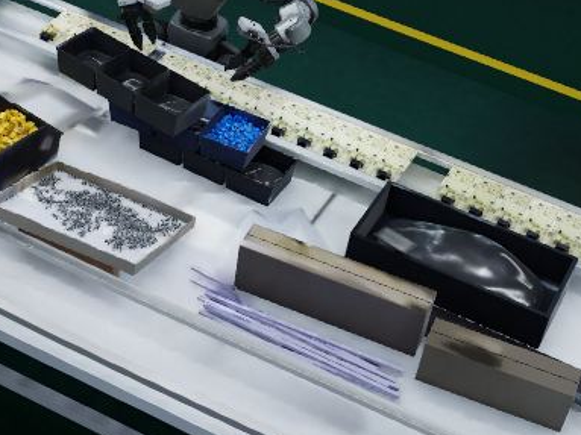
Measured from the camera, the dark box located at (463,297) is two hundred sixty-five centimetres away.
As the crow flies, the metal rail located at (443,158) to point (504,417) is seventy centimetres.
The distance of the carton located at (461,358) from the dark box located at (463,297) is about twenty-two centimetres.
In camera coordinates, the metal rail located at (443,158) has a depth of two hundred ninety-seven centimetres.
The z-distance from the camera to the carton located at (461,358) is two hundred forty-five centimetres.
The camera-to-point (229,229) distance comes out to two hundred seventy-eight centimetres.
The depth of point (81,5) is four hundred sixty-one centimetres.
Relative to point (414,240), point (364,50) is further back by one hundred eighty-five centimetres.
